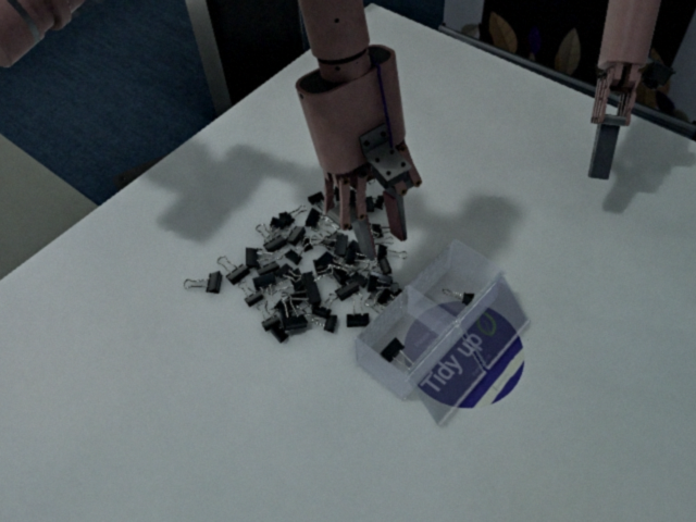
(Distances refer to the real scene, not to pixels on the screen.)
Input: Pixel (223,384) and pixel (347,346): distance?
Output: Roughly 0.14 m.
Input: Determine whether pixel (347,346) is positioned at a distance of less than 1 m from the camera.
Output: yep
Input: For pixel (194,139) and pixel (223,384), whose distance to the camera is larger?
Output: I think pixel (194,139).
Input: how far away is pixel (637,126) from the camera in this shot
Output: Somewhere near 0.87 m.
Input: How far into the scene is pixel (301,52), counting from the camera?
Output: Pixel (301,52) sits about 1.03 m away.
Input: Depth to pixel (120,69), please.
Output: About 2.21 m from the camera.
